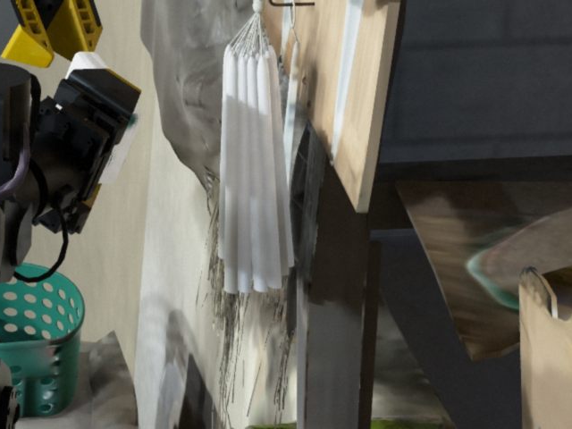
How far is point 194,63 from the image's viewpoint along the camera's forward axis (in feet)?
8.675

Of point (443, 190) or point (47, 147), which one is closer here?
point (47, 147)

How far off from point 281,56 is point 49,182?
15.00 inches

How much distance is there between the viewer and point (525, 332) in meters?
1.931

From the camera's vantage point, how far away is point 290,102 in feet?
7.386

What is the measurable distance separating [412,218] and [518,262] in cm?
10.8

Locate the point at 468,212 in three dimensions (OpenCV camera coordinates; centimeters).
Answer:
(15.0, -0.2, 219.8)

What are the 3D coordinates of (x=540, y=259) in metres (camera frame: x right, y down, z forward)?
(0.202, 0.036, 2.131)

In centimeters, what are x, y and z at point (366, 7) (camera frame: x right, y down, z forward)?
(6.2, -15.9, 206.0)

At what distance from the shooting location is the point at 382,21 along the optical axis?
2.016m

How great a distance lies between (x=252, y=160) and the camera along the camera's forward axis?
2191 mm

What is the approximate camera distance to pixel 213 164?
271.0 centimetres

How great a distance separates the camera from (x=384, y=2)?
201.2cm

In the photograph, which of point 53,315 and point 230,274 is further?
point 53,315

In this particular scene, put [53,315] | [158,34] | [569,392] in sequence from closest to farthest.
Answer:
[569,392] < [158,34] < [53,315]

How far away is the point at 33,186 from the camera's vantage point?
1.977m

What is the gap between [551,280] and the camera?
192.0cm

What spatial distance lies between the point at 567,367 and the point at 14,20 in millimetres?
611

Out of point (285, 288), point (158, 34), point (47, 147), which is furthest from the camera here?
point (158, 34)

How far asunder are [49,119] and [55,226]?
0.085m

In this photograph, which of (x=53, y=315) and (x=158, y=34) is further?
(x=53, y=315)

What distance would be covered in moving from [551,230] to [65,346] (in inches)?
34.96

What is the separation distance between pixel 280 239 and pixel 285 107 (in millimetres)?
157
